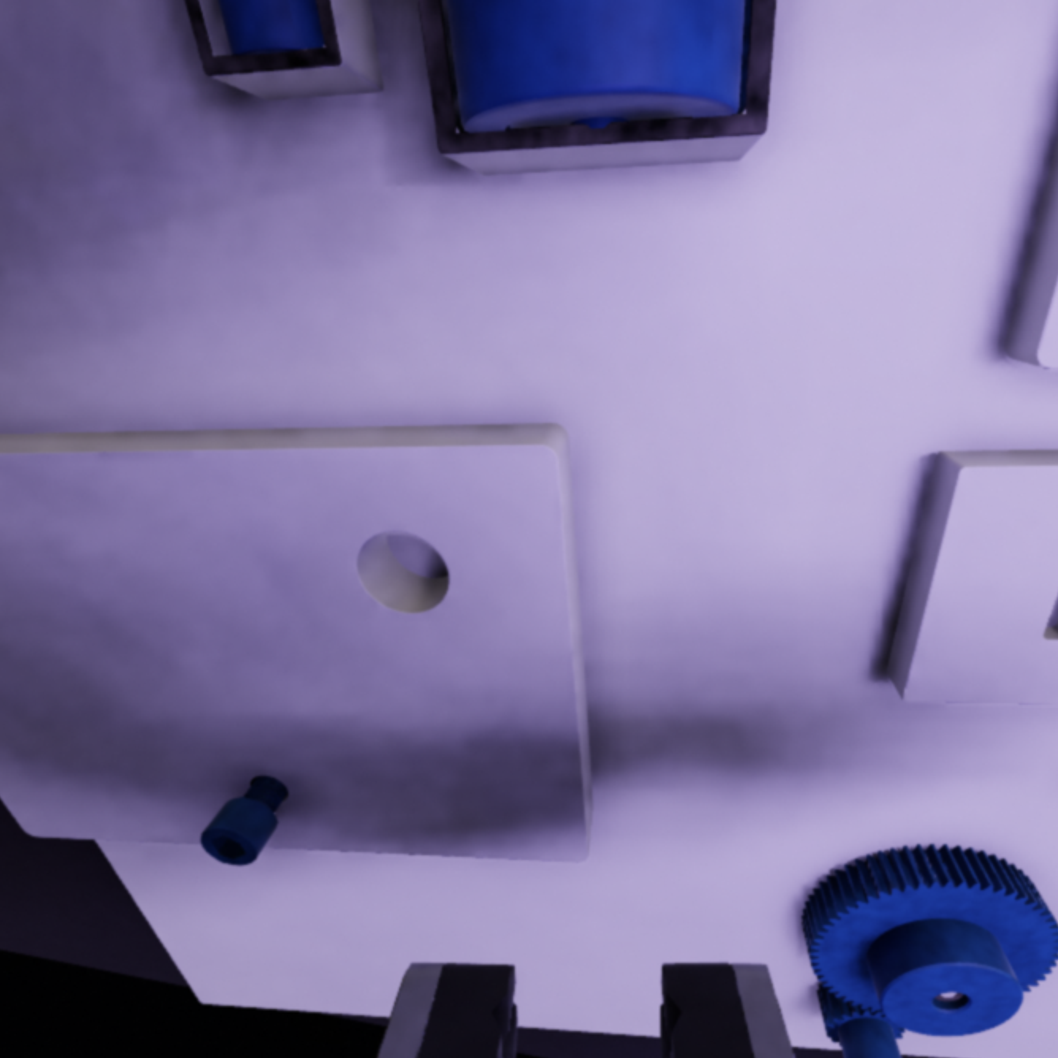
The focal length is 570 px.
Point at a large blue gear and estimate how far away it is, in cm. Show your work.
Position in the image: (873, 947)
Opposite edges: (932, 844), (932, 1035)
Apparent size = 1035 - 844 = 191 px
Real size ≈ 5.1 cm
Depth = focal length · real size / apparent size = 570 · 5.1 / 191 = 15.2 cm
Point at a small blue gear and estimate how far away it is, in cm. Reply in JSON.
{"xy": [865, 1031], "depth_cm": 16.1}
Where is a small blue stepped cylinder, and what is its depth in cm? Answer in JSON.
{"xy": [255, 814], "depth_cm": 12.4}
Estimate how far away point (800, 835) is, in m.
0.15
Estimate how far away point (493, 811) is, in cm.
13.3
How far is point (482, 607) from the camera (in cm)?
10.7
